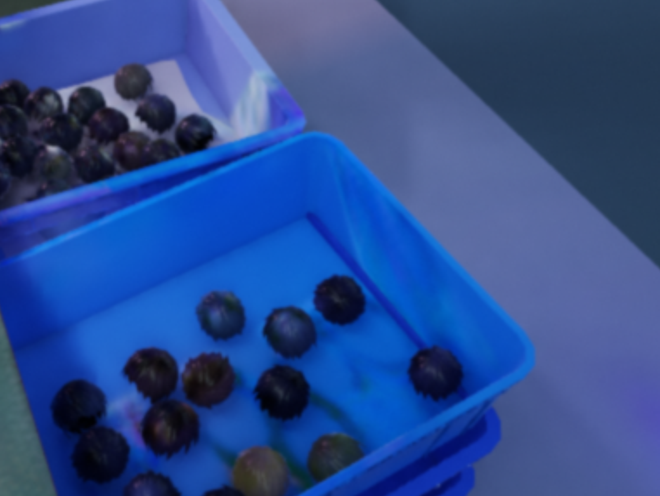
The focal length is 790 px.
viewer distance to point (71, 495): 92.0 centimetres.
point (357, 394) depth (from camera): 104.9 centimetres.
true distance point (110, 491) to point (357, 394): 32.9 centimetres.
depth at point (110, 491): 92.9 centimetres.
lens-to-point (35, 92) distance: 123.1 centimetres.
which nearer point (258, 361) or point (439, 16): Point (258, 361).
